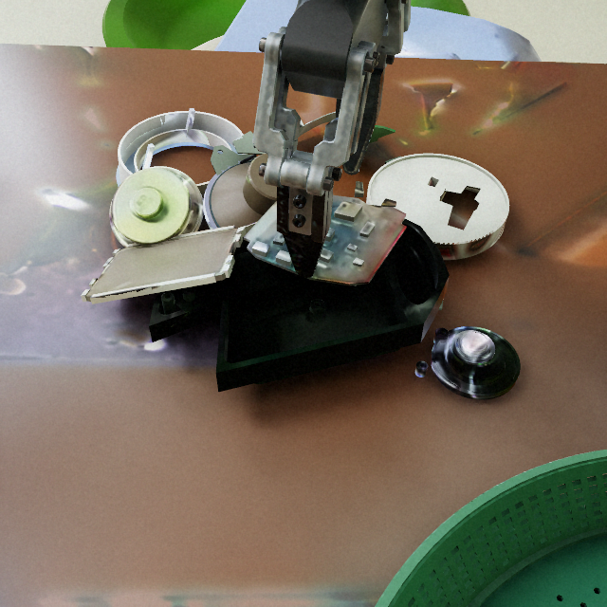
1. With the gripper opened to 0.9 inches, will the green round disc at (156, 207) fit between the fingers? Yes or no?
No.
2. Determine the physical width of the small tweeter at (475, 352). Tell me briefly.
1.7 inches
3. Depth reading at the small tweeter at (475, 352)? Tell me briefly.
Somewhere near 15.3 inches.
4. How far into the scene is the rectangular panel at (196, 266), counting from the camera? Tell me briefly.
Approximately 15.5 inches.
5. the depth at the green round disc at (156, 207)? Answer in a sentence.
The camera is 17.2 inches from the green round disc at (156, 207).
